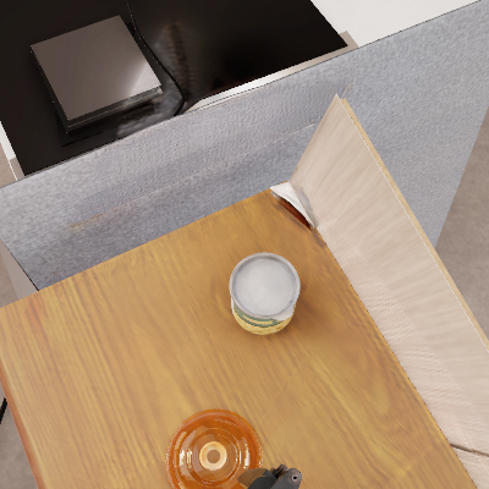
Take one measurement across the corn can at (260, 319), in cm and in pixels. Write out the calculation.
Actual size ≈ 5.3 cm
Opposite edges: (233, 313), (285, 326)
Apparent size = √((285 − 233)² + (326 − 313)²) = 54 px
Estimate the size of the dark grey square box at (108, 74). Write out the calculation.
Actual size ≈ 11.6 cm
Opposite edges: (50, 95), (147, 61)
Apparent size = √((147 − 50)² + (95 − 61)²) = 103 px
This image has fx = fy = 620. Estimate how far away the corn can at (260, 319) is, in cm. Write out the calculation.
Depth = focal length × actual size / apparent size = 620 × 5.3 / 54 = 60.9 cm
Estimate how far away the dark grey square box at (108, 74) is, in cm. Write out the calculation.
Depth = focal length × actual size / apparent size = 620 × 11.6 / 103 = 69.8 cm
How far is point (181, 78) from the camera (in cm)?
73.7
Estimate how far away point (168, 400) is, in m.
0.589
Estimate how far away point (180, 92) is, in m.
0.719
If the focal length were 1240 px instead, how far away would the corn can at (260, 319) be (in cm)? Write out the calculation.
Depth = focal length × actual size / apparent size = 1240 × 5.3 / 54 = 121.7 cm
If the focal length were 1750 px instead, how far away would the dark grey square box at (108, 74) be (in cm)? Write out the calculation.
Depth = focal length × actual size / apparent size = 1750 × 11.6 / 103 = 197.1 cm
